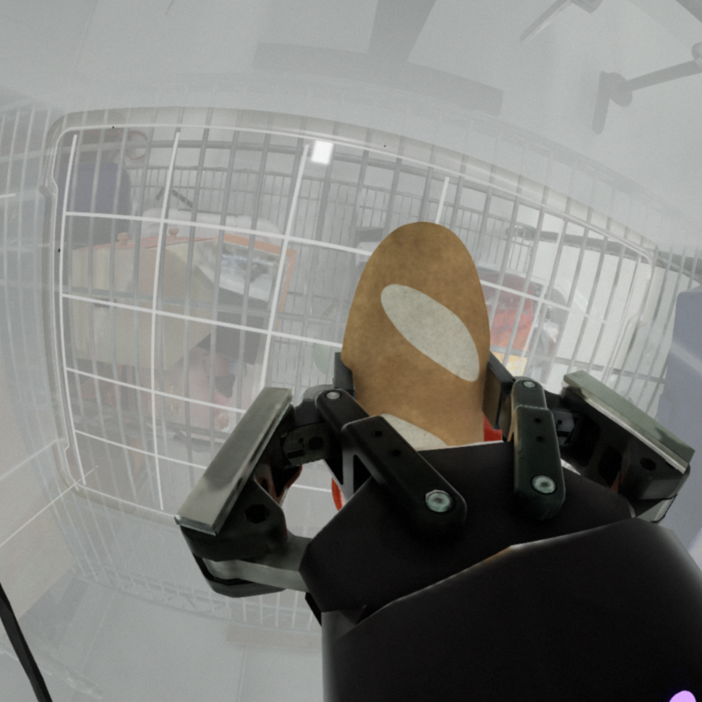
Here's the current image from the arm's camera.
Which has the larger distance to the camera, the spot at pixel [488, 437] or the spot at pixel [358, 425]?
the spot at pixel [488, 437]
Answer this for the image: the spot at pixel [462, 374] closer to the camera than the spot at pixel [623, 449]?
nope
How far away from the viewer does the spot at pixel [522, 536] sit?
0.066 m
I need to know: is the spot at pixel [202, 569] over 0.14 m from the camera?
nope
